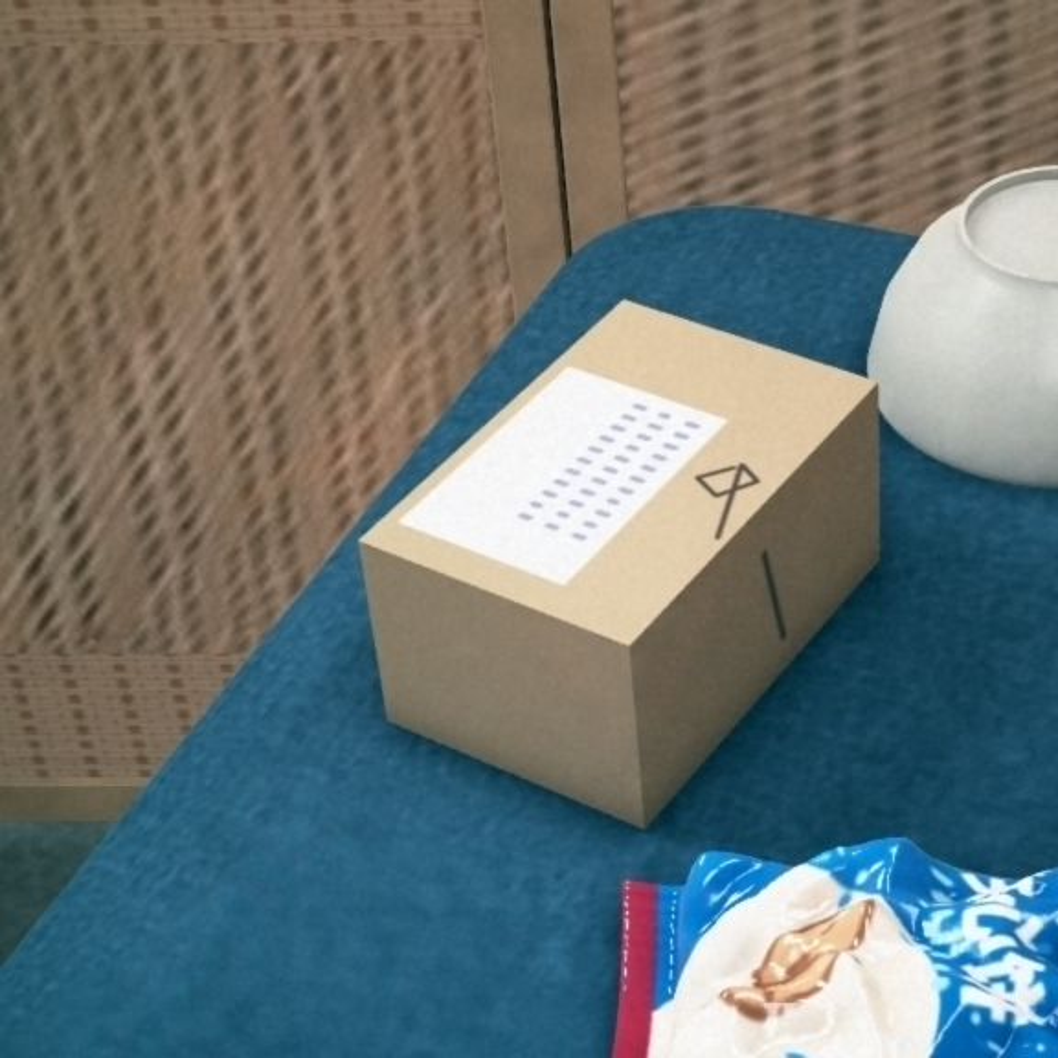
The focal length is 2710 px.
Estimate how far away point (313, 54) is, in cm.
132.8
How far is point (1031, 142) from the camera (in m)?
1.345
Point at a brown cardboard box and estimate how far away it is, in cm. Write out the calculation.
Position in the image: (711, 561)
Edges: (448, 746), (791, 353)
Span in the image = sqrt((791 - 448)**2 + (746 - 353)**2) = 522 px
Real span ~ 14.0 cm
Distance from the camera = focal length * real span / span in the image = 2710 * 14.0 / 522 = 72.7 cm
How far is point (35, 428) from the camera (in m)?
1.484
